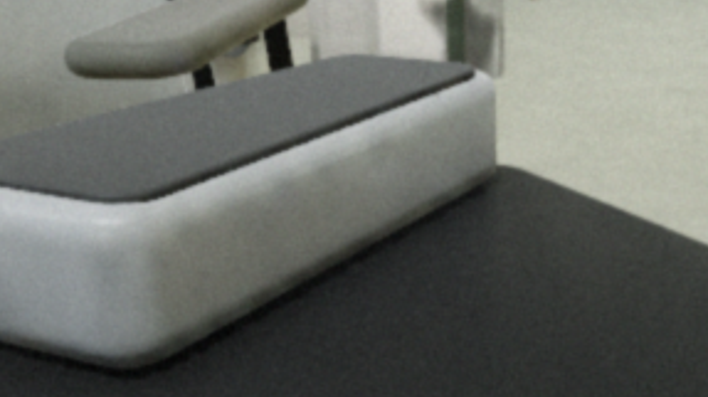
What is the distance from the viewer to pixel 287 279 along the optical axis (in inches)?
4.88

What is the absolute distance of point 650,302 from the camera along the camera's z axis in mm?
118

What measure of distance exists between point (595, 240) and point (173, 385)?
6.3cm

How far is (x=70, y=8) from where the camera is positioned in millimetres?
1102

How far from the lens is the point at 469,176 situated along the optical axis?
0.508 ft

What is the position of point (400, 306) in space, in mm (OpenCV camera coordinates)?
(6, 14, 122)

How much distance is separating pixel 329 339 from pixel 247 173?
2.2cm

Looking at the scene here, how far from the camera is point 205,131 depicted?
0.419 feet

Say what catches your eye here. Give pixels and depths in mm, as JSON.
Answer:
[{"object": "small rectangular box", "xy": [210, 210], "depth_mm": 112}]

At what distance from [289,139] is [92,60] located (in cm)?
55.6

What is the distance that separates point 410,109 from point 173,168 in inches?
1.59

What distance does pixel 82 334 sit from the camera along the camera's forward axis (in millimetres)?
109

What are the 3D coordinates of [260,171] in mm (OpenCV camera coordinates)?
(-11, -3, 118)

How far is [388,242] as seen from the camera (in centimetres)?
14.1

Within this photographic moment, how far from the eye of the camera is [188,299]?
0.11m
